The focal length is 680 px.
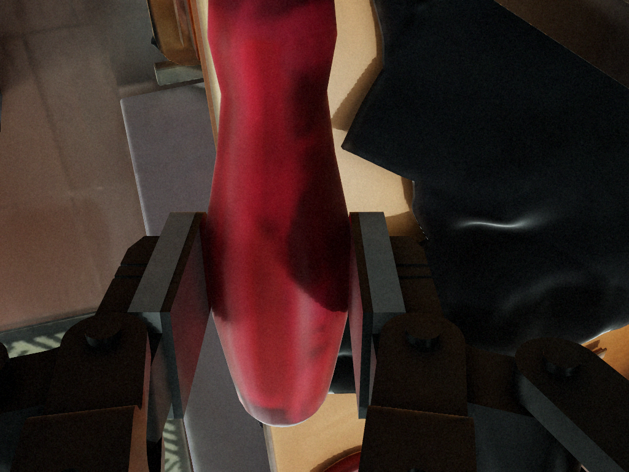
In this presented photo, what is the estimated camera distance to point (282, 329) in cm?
13.1

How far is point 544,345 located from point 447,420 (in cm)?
2.7

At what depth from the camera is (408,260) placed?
0.12 meters

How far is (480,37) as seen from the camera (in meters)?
0.23

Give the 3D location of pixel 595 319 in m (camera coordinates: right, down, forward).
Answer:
(0.122, 0.036, 0.295)

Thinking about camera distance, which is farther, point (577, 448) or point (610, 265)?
point (610, 265)

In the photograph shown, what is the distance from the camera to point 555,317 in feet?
0.98

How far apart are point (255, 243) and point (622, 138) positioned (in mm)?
205

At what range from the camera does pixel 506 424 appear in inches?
3.64

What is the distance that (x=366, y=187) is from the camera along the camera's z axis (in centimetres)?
26.9

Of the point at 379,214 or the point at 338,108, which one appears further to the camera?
the point at 338,108

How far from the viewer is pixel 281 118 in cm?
11.1

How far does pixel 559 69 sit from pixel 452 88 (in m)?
0.04

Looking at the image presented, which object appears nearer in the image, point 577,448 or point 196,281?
point 577,448

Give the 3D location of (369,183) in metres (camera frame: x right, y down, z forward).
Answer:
(0.022, -0.021, 0.268)

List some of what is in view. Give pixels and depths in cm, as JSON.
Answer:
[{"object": "red handled screwdriver", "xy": [273, 365], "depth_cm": 13.7}]

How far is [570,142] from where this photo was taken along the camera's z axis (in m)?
0.26

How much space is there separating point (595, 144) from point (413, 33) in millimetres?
91
